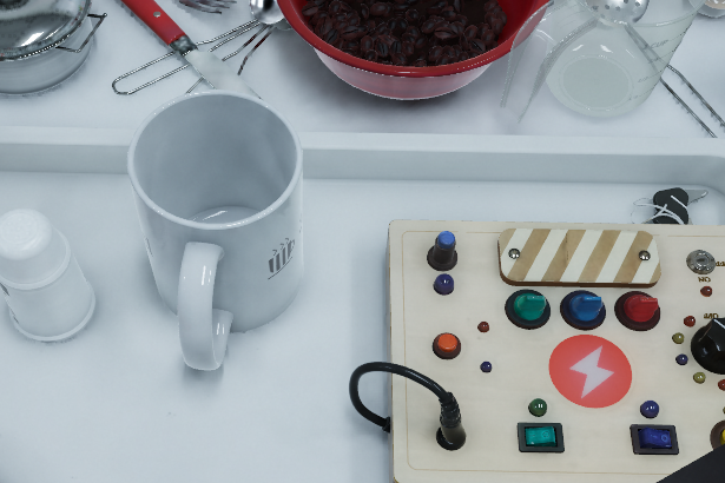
Q: Before I go further, how long is the mug at [231, 154]?
A. 0.123 m
B. 1.268 m
C. 0.582 m
D. 0.267 m
A: A
Q: Does the width of the mug at [231, 154] exceed 0.17 m?
A. Yes
B. No
A: B
Q: Does the white shaker at [51, 290] stretch wider than 0.02 m?
A. Yes
B. No
A: A
